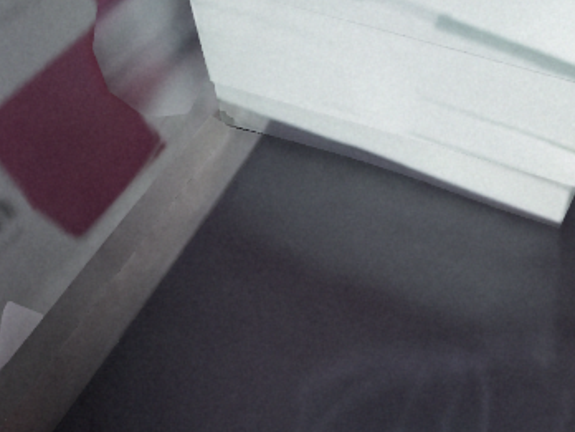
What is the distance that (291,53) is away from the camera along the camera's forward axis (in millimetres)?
278

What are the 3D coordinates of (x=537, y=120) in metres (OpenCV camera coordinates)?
(0.115, -0.045, 0.242)

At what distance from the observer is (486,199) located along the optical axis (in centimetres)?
28.3

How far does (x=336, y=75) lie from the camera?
0.904ft

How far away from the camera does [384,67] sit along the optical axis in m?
0.260

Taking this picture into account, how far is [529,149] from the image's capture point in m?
0.255

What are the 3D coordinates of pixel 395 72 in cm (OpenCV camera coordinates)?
(5.1, -6.6, 25.9)

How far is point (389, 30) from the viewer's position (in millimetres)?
246

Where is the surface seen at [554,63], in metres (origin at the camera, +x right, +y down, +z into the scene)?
(0.111, -0.064, 0.221)

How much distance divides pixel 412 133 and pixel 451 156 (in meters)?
0.024

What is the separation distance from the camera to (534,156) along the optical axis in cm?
25.6

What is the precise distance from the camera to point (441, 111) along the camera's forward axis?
10.35 inches

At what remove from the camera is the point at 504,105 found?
245 mm
